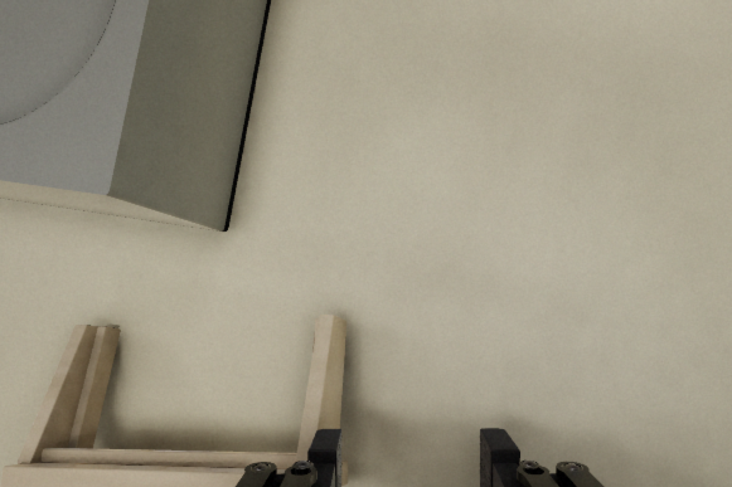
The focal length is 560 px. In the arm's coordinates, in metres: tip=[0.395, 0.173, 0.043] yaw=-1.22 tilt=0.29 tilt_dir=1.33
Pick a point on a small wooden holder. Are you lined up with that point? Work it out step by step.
Small wooden holder: at (59, 427)
Where the gripper would land: (430, 440)
Error right in the picture ≈ -0.128 m
Error up in the picture ≈ 0.003 m
Picture right, in the arm's axes = (cos(yaw), sin(yaw)) = (cos(-1.22), sin(-1.22)) = (0.344, -0.939)
Picture up, in the arm's axes = (-sin(yaw), cos(yaw)) = (0.939, 0.344)
Move = error right * picture right + error up * picture up = -0.128 * (0.344, -0.939) + 0.003 * (0.939, 0.344) = (-0.041, 0.121) m
New position = tip + move = (0.395, 0.173) + (-0.041, 0.121) = (0.354, 0.294) m
Distance to move = sqrt((-0.041)^2 + 0.121^2) = 0.128 m
Lined up (within 0.02 m)? 0.128 >= 0.02, so no
